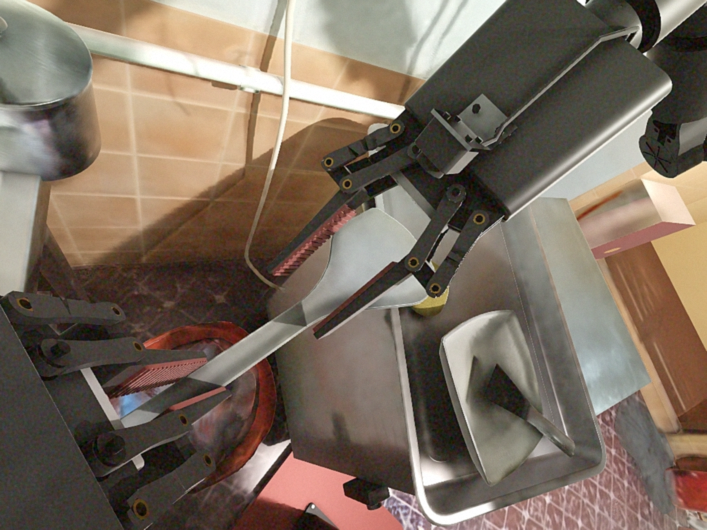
Please identify which of the kitchen utensil at 505,399 and the long carton at 612,230 is nearest the camera. Answer in a sentence.
The kitchen utensil is closer to the camera.
Please identify which of the spot at 366,115 and the spot at 38,410 is nearest the camera. Answer in a sentence.
The spot at 38,410 is closer to the camera.
Please identify which of the spot at 147,94 and the spot at 273,197 is nearest the camera. Answer in a sentence.
The spot at 147,94 is closer to the camera.
Please identify which of the spot at 257,401 and the spot at 275,40 is nearest the camera. Answer in a sentence.
The spot at 275,40 is closer to the camera.
Let me know the depth of the spot at 509,168. Answer in centimeters. Answer in a sentence.
The spot at 509,168 sits about 18.5 cm away.
Between the kitchen utensil at 505,399 and the spot at 257,401, how far is it in centimeters? Tell me briefly.
Estimated: 54.4 cm.
